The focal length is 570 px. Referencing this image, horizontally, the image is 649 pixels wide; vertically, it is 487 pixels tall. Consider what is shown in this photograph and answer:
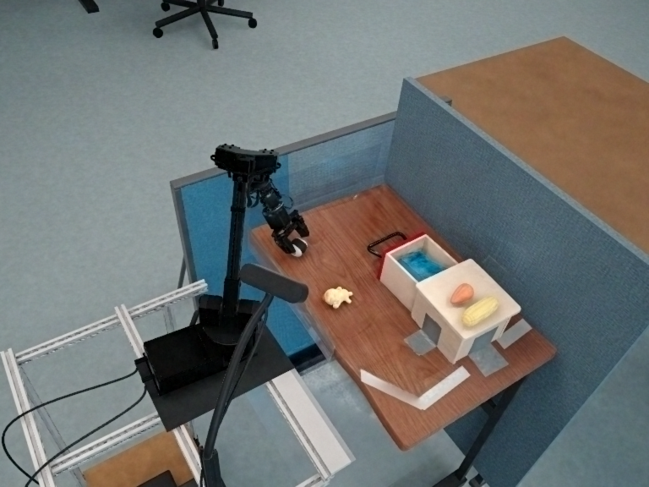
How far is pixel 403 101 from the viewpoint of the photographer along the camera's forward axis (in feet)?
4.303

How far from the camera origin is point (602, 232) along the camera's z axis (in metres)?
0.977

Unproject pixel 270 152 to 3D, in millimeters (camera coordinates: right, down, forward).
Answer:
(-88, -149, 927)

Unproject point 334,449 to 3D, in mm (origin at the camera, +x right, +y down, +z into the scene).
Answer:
(16, 347, 954)

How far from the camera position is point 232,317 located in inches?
40.37

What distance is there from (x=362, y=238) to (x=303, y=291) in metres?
0.630

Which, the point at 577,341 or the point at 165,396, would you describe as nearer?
the point at 165,396

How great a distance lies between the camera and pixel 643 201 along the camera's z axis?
150.4 centimetres

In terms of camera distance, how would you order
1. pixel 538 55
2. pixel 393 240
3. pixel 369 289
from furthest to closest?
pixel 538 55 > pixel 393 240 > pixel 369 289

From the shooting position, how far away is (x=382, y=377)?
108.3cm

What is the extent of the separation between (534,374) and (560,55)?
1.323m

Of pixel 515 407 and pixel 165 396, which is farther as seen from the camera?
pixel 515 407

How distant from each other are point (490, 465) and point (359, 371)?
0.688 m

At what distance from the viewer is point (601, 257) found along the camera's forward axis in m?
0.996

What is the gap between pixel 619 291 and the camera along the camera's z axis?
0.989 metres

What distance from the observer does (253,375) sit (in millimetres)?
1036

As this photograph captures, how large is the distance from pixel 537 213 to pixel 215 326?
639 millimetres

